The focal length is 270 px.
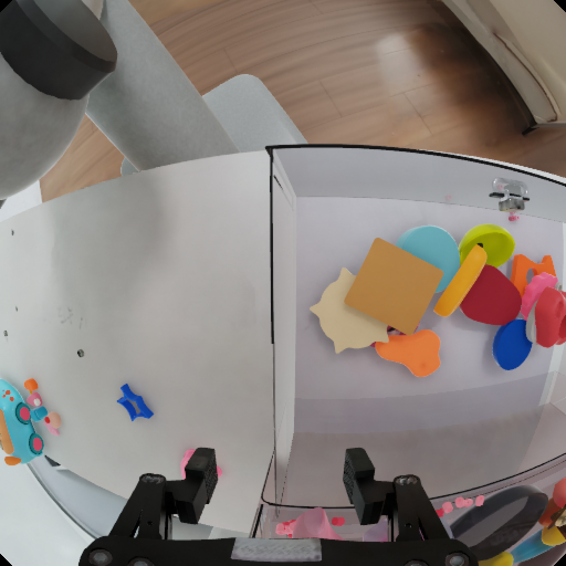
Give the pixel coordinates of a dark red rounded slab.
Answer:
[499, 296]

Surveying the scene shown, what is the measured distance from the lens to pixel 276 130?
563 mm

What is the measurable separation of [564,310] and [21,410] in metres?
0.762

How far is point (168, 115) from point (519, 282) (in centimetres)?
47.9

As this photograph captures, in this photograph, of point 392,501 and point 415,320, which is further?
point 415,320

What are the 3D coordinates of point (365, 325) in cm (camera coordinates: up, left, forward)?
(-3.2, -6.2, 19.4)

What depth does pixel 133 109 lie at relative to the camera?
0.286m

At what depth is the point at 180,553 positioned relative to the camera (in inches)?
1.43

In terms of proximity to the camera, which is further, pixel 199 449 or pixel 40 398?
pixel 40 398

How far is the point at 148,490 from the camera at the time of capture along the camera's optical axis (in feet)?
0.203

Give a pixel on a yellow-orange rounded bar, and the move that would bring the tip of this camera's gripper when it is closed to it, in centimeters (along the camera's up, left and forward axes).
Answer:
[467, 276], offset (8.3, -13.8, 7.5)

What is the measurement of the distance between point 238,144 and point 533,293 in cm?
62.6

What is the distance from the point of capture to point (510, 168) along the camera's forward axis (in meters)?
0.089

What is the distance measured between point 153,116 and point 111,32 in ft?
0.497

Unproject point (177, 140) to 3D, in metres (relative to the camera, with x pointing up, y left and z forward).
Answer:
(0.218, 0.162, 0.353)

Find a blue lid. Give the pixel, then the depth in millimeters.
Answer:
(515, 342), 181 millimeters

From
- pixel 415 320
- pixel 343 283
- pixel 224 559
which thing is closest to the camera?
pixel 224 559

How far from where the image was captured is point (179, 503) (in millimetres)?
63

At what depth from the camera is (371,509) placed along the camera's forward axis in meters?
0.063

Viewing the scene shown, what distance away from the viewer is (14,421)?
0.265m
